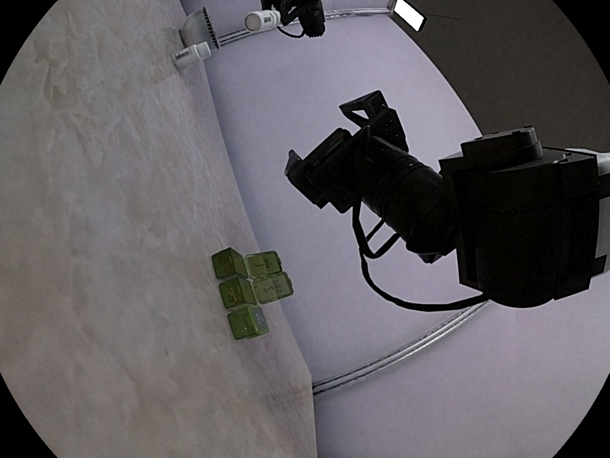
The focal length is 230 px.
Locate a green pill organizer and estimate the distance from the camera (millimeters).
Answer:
(236,298), 195 millimeters

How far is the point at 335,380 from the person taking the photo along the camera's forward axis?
0.498 metres

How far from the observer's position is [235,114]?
2.029 ft

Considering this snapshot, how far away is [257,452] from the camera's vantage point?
0.108m

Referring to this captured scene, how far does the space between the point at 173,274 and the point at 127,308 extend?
55mm

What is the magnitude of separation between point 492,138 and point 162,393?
0.185 m

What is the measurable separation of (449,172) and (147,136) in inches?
8.41

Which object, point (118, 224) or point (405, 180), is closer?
point (118, 224)

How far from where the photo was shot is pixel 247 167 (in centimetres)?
59.4

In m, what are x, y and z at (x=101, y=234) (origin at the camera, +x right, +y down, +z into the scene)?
(-0.093, 0.002, 0.078)

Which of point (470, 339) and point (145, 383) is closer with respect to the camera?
point (145, 383)

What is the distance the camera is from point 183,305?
0.130m

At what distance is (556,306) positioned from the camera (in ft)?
0.962

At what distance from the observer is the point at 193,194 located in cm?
22.5

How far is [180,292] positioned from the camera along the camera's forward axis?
0.134m

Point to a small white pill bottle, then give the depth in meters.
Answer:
(270, 19), 0.202 meters

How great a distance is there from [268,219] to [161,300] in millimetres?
471

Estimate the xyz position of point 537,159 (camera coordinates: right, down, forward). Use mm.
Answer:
(100, -30, 61)

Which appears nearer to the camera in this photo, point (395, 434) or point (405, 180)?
point (405, 180)
